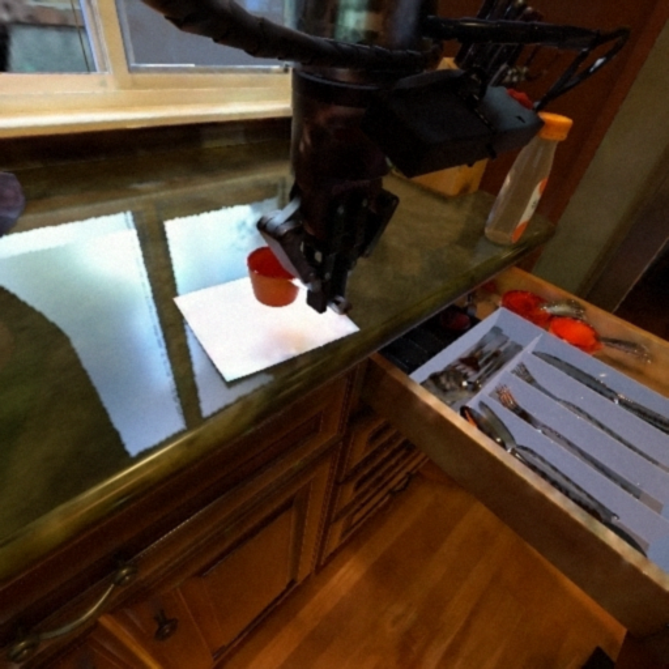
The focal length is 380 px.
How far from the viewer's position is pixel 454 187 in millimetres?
747

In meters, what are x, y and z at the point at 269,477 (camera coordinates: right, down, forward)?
(-0.078, 0.173, 0.460)

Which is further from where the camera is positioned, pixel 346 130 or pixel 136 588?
pixel 136 588

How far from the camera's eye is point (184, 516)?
39.2 cm

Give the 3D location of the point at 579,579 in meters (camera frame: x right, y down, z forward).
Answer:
(0.264, 0.264, 0.411)

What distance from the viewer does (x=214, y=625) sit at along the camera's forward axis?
64.4 centimetres

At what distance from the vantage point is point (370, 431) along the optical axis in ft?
2.096

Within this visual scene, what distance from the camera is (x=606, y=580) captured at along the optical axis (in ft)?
1.266

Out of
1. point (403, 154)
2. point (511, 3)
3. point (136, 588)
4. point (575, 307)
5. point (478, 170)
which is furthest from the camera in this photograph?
point (478, 170)

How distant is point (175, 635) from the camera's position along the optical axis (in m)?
0.532

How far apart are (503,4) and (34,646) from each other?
0.930 m

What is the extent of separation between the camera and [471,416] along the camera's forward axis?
1.633 ft

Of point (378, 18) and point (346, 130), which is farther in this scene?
point (346, 130)

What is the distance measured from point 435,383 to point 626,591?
11.26 inches

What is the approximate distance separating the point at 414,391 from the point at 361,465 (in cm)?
29.2

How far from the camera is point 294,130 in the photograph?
0.246 meters

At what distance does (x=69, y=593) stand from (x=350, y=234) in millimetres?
395
